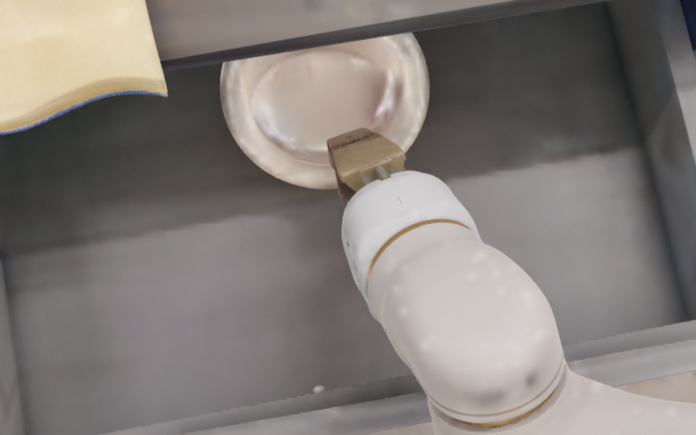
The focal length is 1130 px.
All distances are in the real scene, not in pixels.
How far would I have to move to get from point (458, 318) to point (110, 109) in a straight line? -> Approximately 0.400 meters
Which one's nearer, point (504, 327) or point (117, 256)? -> Point (504, 327)
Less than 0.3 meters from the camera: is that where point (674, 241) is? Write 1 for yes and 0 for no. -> 0
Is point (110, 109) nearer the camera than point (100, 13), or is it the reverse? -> Point (100, 13)
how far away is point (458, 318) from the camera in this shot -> Approximately 0.570 meters
